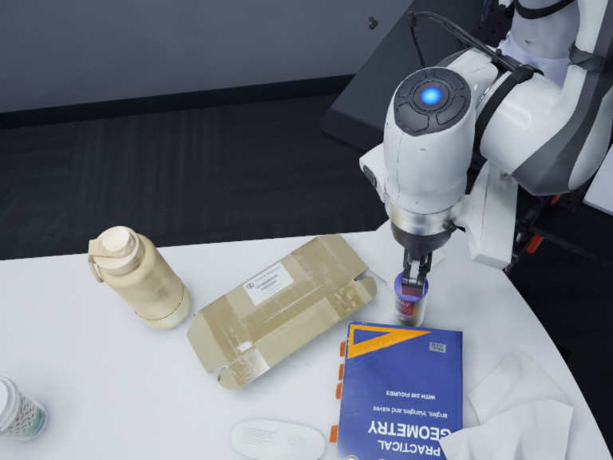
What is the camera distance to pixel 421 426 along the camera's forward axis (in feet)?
2.86

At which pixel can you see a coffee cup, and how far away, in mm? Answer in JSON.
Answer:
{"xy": [26, 423], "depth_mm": 922}

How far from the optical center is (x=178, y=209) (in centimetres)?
202.3

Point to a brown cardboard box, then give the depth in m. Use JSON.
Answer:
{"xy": [294, 297], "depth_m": 0.974}

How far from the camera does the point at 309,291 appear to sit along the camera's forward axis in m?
0.97

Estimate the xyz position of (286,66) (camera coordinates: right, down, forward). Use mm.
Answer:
(-68, -571, 2064)

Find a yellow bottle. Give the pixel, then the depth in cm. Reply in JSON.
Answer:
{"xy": [151, 288], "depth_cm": 90.8}

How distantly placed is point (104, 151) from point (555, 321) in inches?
64.49

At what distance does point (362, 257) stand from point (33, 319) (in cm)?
61.2

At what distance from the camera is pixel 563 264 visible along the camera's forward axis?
177.1cm

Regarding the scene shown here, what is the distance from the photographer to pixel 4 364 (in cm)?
104.3

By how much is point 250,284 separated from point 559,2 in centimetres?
62.1

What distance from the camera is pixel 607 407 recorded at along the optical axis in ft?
5.14

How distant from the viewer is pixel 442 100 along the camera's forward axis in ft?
1.70

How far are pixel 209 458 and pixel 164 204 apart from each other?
49.10 inches

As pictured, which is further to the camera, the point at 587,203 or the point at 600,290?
the point at 600,290

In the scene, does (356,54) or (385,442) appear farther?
(356,54)

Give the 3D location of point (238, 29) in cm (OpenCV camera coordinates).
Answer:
(-22.1, -64.8, 191.2)

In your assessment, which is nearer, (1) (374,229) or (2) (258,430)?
(2) (258,430)

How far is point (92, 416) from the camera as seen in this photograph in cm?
98.1
